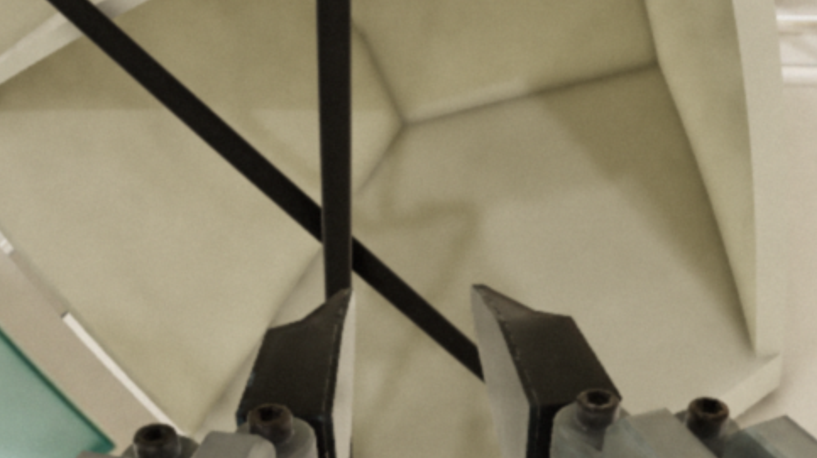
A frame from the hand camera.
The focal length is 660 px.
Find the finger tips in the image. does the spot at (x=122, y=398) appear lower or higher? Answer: Lower.
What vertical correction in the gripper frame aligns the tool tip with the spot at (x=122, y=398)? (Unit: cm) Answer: Down by 14.5 centimeters.
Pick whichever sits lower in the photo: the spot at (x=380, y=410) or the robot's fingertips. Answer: The spot at (x=380, y=410).
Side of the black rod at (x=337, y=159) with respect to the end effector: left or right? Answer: Left.
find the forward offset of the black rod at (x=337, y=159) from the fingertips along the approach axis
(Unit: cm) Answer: 7.9 centimeters.
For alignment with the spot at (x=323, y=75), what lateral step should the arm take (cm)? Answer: Left by 2.4 centimeters.
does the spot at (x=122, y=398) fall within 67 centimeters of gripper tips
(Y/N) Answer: Y.
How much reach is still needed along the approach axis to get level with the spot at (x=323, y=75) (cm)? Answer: 7.1 centimeters.
